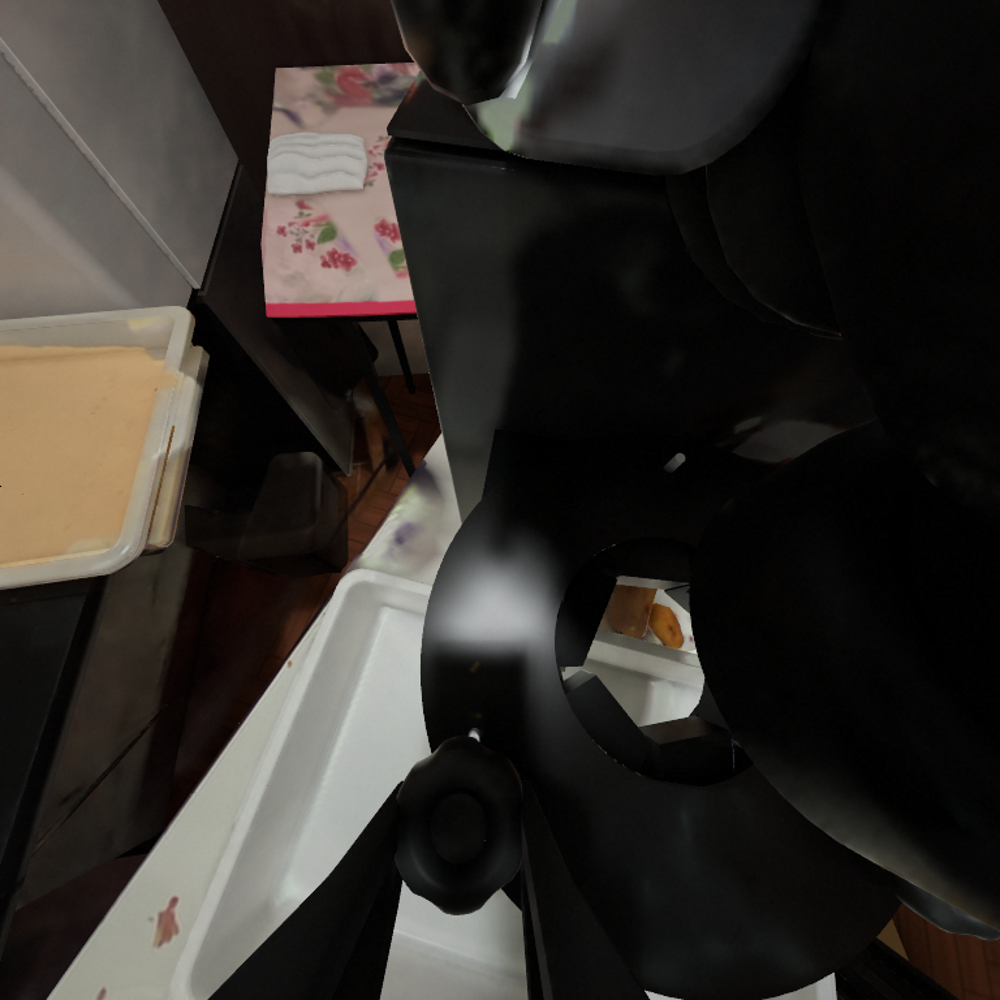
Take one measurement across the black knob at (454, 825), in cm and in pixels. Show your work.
Real span ≈ 3.1 cm
Edges: (398, 825), (520, 825)
Span in pixels = 520 - 398 = 122 px
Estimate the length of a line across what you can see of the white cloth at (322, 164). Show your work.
Real span ≈ 15.9 cm
Edges: (267, 164), (368, 164)
Span in pixels = 368 - 267 = 101 px
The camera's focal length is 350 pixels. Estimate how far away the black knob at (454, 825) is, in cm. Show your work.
Depth = focal length · real span / span in pixels = 350 · 3.1 / 122 = 8.9 cm
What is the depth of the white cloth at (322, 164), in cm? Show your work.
Depth = focal length · real span / span in pixels = 350 · 15.9 / 101 = 55.1 cm
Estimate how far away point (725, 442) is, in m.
0.199
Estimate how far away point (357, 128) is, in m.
0.619
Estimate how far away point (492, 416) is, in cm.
21.3
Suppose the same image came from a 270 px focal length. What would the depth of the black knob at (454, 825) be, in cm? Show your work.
Depth = focal length · real span / span in pixels = 270 · 3.1 / 122 = 6.9 cm
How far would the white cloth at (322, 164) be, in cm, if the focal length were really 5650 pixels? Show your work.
Depth = focal length · real span / span in pixels = 5650 · 15.9 / 101 = 889.5 cm
